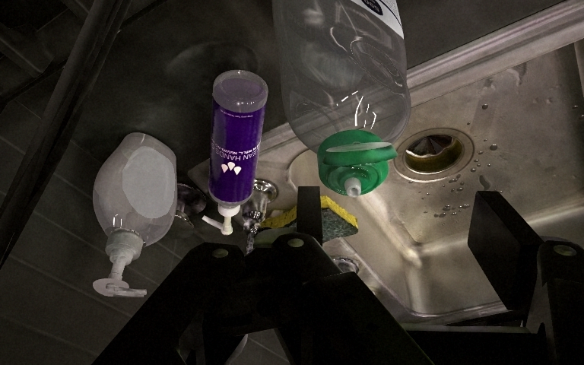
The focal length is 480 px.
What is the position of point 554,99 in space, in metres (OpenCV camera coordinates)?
(0.340, -0.108, 0.618)

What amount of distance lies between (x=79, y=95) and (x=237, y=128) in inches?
12.92

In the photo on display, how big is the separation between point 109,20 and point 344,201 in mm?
618

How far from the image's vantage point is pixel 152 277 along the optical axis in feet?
1.765

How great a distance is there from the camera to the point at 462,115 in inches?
25.39

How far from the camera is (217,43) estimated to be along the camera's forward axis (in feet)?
1.343

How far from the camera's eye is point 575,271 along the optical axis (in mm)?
110

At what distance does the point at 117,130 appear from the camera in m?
0.490

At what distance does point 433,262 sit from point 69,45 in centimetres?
73.7

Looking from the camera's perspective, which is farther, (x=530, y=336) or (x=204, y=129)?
(x=204, y=129)

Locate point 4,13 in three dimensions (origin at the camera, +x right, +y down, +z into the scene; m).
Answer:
(-0.201, -0.118, 0.335)

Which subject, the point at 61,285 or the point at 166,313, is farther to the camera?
the point at 61,285

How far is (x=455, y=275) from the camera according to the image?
844 millimetres

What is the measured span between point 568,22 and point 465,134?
11.68 inches

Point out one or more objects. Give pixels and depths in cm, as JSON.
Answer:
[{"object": "clear dish soap bottle", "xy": [343, 95], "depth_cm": 20.2}, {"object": "clear soap dispenser", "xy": [145, 182], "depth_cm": 45.8}, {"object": "purple bottle", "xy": [246, 112], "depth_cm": 40.5}]

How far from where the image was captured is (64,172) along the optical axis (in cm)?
48.1

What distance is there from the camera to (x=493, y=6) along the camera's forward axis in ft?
1.247

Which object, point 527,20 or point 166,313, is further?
point 527,20
